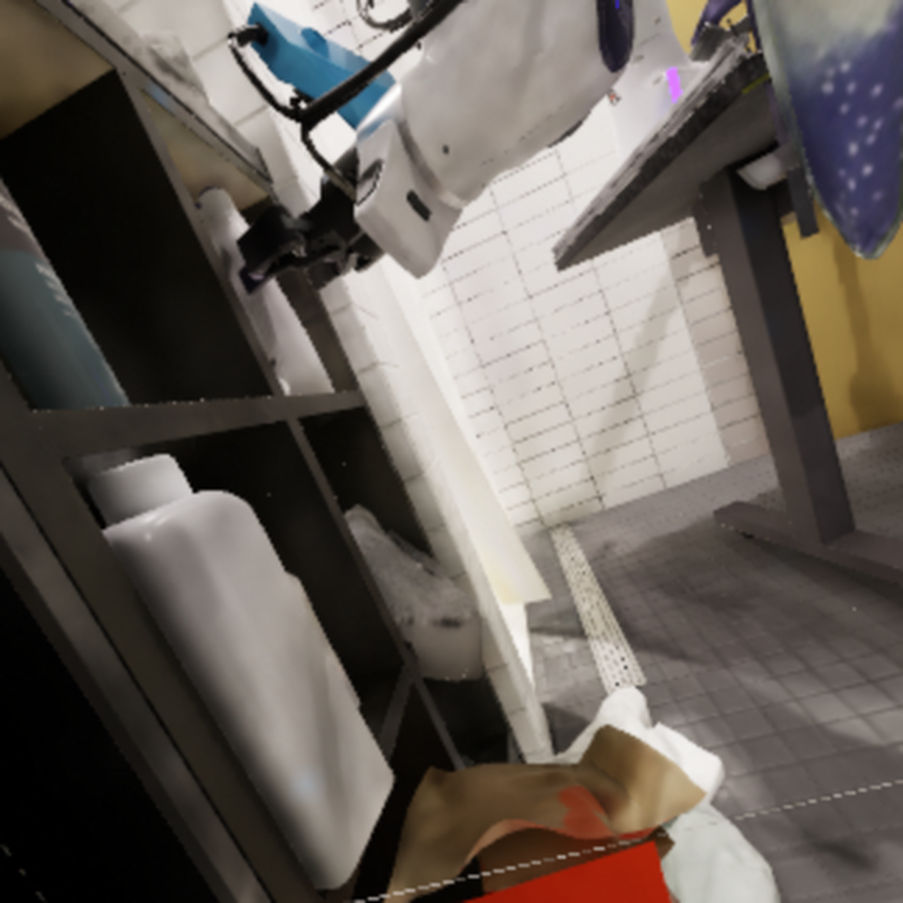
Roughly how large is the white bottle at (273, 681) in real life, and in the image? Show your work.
Real size ~ 18.5 cm
Edge pixels: (167, 504), (367, 838)
Size in the image = sqrt((367 - 167)**2 + (838 - 504)**2) = 389 px
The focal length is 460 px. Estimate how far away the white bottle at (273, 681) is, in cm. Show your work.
Distance = focal length * real size / size in the image = 460 * 18.5 / 389 = 21.9 cm
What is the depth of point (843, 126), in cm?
27.7
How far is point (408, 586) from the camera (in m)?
0.441
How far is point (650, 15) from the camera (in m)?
0.649
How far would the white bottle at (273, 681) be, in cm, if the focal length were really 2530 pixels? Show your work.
Distance = focal length * real size / size in the image = 2530 * 18.5 / 389 = 120.3 cm
